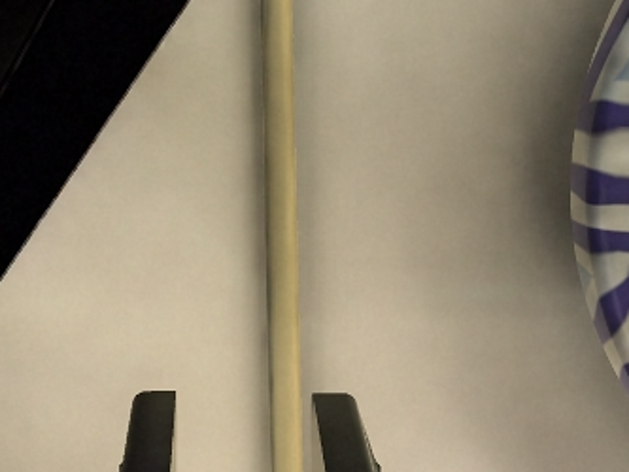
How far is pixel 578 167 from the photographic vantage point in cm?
23.0

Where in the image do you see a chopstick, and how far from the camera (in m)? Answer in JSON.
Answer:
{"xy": [274, 168], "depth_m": 0.253}

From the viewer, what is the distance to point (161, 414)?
19.4 cm

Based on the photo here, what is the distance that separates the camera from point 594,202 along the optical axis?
226 millimetres

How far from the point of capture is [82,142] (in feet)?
3.298

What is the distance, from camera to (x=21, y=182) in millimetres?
1008
